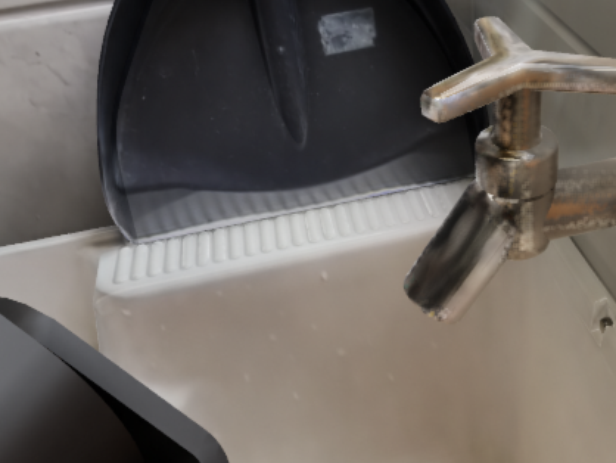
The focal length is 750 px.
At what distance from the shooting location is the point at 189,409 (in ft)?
1.813

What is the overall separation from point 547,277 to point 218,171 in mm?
228

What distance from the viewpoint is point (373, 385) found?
1.848ft

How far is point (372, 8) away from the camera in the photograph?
0.496m

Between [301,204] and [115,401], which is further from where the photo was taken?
[301,204]

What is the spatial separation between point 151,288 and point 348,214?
138 mm

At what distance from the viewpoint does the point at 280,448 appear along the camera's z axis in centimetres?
58.5

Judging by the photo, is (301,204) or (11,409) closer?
(11,409)

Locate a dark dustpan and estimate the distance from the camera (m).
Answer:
[254, 46], 0.498 m

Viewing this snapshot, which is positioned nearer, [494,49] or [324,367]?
[494,49]

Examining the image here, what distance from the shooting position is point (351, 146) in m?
0.515

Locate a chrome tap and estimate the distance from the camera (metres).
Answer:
(520,218), 0.205 metres

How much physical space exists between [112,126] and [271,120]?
0.335ft

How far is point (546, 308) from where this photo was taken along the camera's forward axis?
1.508 ft

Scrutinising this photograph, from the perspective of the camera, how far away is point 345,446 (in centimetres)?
59.2

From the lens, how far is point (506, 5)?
0.454 meters

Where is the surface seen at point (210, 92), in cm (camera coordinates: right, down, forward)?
(-6.4, -9.2, 50.4)

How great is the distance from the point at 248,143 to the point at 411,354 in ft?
0.638

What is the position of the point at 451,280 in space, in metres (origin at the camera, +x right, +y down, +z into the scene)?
(0.042, 0.014, 0.216)

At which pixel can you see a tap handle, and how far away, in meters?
[509,71], 0.182 meters
